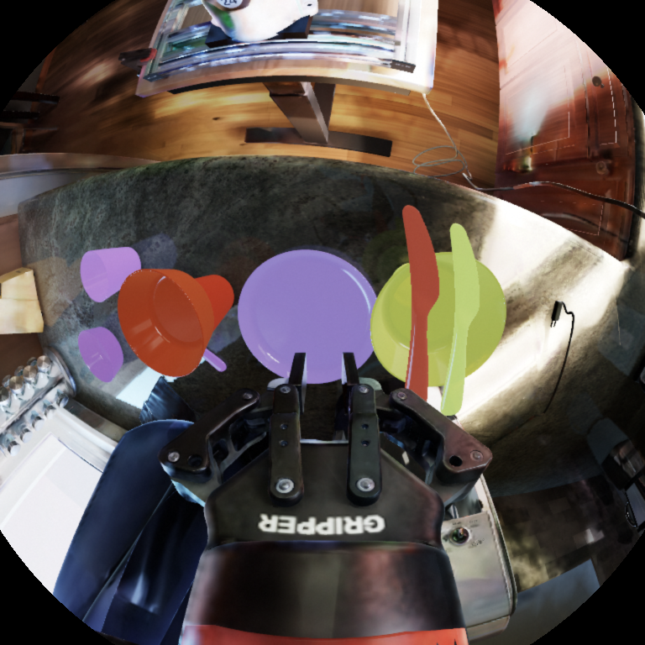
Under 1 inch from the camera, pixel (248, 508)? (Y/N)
N
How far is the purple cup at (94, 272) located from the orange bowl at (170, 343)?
About 7.9 inches.
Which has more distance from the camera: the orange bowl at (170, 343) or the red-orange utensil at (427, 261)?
The orange bowl sits farther back.
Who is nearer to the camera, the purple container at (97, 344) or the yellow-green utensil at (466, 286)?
Closer: the yellow-green utensil
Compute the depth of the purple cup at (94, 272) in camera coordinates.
I'd estimate 11.8 inches.
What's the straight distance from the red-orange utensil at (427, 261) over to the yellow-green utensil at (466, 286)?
Best guess: 1.5 inches.
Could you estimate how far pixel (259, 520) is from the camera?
2.6 inches, roughly.
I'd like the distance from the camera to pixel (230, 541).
I'd estimate 2.2 inches.
